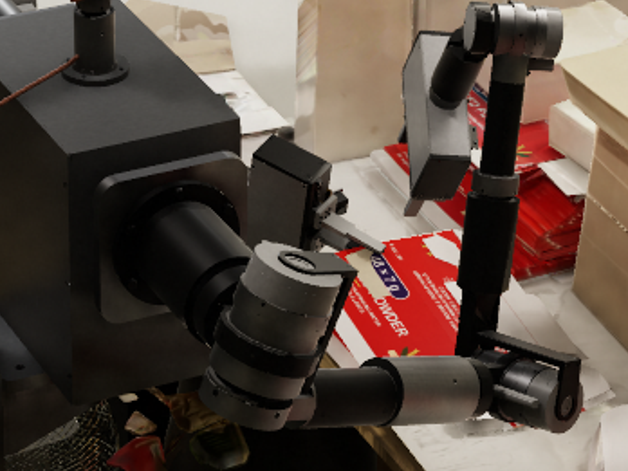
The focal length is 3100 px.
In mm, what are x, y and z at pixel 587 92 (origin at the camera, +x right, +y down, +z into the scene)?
(304, -158, 3447)

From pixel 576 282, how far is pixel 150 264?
2.878ft

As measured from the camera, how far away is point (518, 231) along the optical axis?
366.7 cm

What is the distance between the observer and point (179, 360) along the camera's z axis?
307.0cm

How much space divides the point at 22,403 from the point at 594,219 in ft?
2.582

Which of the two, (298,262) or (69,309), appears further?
(69,309)

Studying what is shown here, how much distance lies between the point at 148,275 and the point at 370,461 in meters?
1.130

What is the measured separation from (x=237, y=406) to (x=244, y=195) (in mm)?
272

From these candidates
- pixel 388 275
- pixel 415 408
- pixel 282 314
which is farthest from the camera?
pixel 388 275

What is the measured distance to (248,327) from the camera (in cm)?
275.4

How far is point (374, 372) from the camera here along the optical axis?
2.924m

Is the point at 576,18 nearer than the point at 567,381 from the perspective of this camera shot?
No

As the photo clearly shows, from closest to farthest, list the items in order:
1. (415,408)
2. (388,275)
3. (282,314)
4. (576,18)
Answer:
(282,314) → (415,408) → (388,275) → (576,18)

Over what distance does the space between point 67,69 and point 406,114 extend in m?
0.390

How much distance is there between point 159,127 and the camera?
2.949 m

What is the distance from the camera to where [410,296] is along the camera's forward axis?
3.530 meters

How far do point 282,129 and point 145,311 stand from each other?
3.355 ft

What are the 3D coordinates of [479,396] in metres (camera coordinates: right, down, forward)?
(0.160, 0.156, 3.008)

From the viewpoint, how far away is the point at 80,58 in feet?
9.924

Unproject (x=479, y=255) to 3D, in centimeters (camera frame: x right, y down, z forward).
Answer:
(16.4, 2.0, 308.0)

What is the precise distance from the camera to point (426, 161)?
10.281 feet

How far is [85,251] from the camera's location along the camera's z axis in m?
2.958
